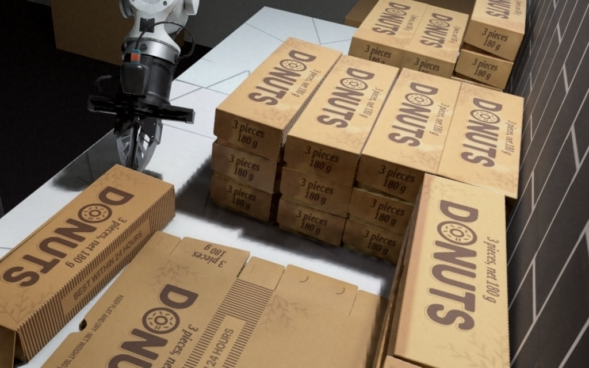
Pixel x=44, y=114 has a depth from the camera of 96 inches.
The estimated depth of pixel x=150, y=10 from the camera is 32 inches.
As far as I can tell, pixel x=34, y=125 is 93 inches from the camera.
Pixel x=338, y=335 sits 26 inches from the camera.
Along the camera's viewing axis, pixel x=149, y=135 is 32 inches out.
Of pixel x=245, y=340 and pixel x=433, y=22, the one in front from the camera's view is pixel x=245, y=340.
